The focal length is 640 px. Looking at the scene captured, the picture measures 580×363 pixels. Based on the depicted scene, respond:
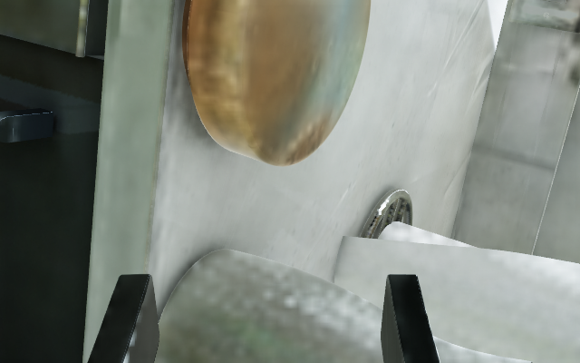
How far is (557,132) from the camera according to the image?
784 mm

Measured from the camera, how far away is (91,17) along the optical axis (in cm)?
29.4

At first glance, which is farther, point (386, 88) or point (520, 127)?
point (520, 127)

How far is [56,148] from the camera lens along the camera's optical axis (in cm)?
33.0

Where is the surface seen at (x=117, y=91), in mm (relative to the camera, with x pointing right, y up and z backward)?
(-75, 39, -277)

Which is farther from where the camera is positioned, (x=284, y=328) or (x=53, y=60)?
(x=53, y=60)

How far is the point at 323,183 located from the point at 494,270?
5.97 inches

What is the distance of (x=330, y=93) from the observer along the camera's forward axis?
12.27 inches

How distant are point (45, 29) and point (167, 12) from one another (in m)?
0.08

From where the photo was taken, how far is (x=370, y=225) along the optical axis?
0.53 meters

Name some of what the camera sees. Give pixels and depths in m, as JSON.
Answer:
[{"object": "paper towel holder", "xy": [401, 194], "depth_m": 0.572}]

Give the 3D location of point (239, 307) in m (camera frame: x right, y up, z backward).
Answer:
(-0.023, -0.057, -0.289)

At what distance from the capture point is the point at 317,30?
283mm

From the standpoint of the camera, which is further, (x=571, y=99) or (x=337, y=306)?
(x=571, y=99)

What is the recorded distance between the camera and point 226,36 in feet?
0.78

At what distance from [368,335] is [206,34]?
0.14 meters

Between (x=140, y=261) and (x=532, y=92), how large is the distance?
63.9 cm

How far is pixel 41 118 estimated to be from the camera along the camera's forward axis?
1.026ft
